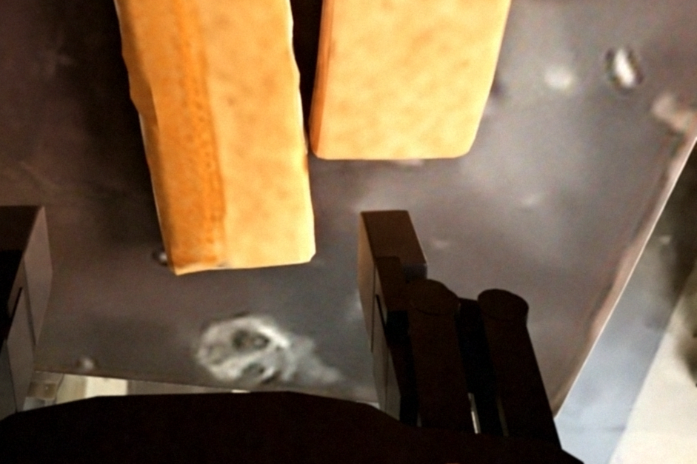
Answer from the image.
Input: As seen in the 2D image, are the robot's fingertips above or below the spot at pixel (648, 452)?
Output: above
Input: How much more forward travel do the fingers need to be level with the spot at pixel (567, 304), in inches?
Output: around 3.0 inches
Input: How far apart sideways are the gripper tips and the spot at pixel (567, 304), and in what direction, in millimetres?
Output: 96 millimetres to the right
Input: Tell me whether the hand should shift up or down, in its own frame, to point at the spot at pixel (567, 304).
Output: down
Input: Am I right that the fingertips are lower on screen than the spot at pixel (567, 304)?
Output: no
